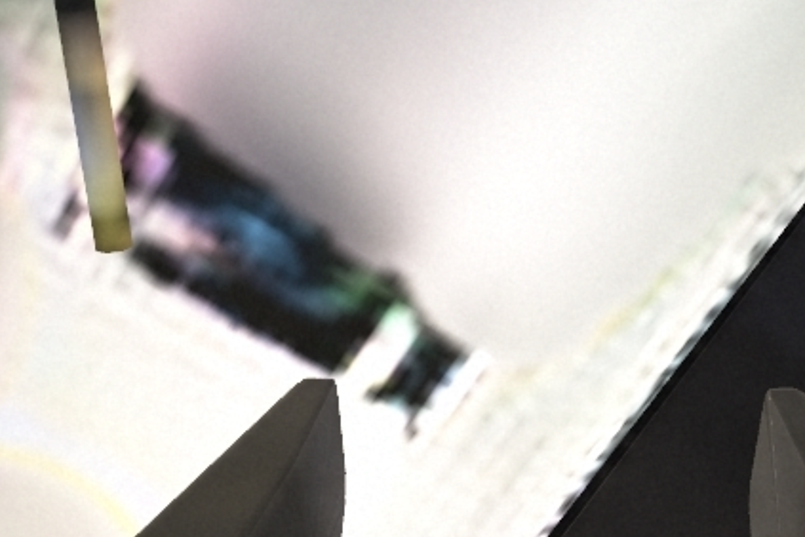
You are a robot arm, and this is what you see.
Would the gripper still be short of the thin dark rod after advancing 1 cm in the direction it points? Yes
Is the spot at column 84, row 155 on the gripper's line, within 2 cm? No
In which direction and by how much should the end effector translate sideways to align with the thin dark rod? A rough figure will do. Left: 5 cm
